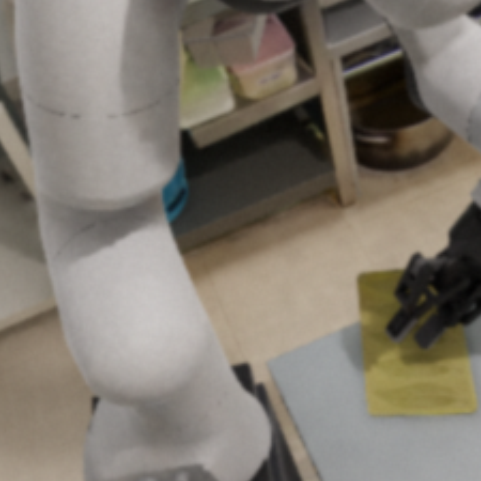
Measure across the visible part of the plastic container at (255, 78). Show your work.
True size ≈ 14.3 cm
Edge pixels: (237, 85), (294, 64)
Size in the image = √((294 − 237)² + (85 − 64)²) = 61 px
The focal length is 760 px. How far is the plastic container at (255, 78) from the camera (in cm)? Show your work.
Depth = focal length × true size / size in the image = 760 × 14.3 / 61 = 178.2 cm
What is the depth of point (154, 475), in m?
0.794
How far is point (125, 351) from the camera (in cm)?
53.6
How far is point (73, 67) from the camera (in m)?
0.457
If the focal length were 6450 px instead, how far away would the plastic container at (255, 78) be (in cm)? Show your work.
Depth = focal length × true size / size in the image = 6450 × 14.3 / 61 = 1512.0 cm
